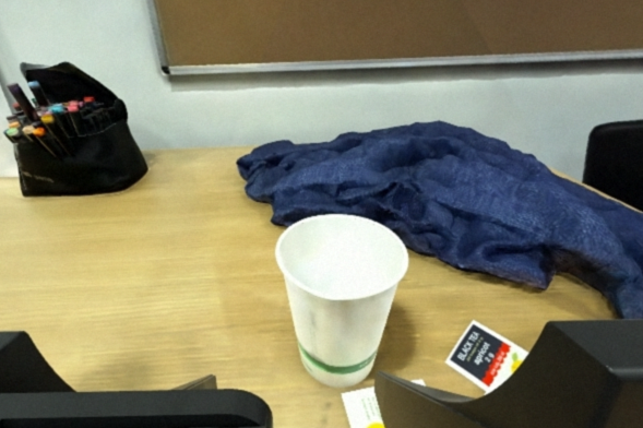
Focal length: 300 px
Operator: Is the arm lined up on the white paper cup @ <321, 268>, give or take 0.013 m?
Robot: No.
Operator: With respect to the gripper, is the tea packet @ <490, 352> located on the left or on the right?
Robot: Right.
Operator: Where do I need to move, side to side and up and down, to be pointing at point <598, 217>?
Robot: Right 0.300 m, up 0.015 m.
Operator: How far away from the fingertips is point <460, 320>?
Robot: 0.203 m.
